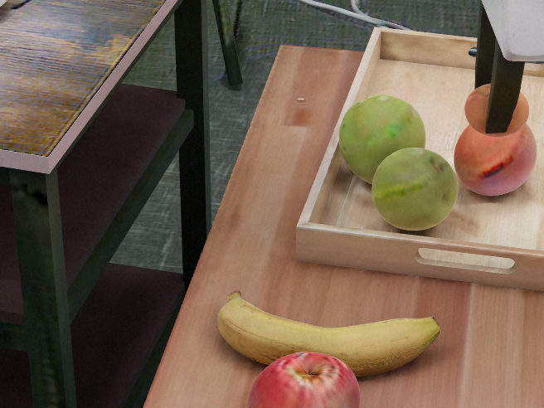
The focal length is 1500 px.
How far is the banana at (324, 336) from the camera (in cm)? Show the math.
Physical span ≈ 16.1 cm
Edge pixels: (217, 322), (423, 350)
Apparent span = sqrt((423 - 217)^2 + (350 - 322)^2) = 208 px
Depth = focal length * physical span / apparent span = 1500 * 16.1 / 208 = 116.1 cm
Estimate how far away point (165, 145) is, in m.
1.624
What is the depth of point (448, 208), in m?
1.303
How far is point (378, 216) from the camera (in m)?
1.344
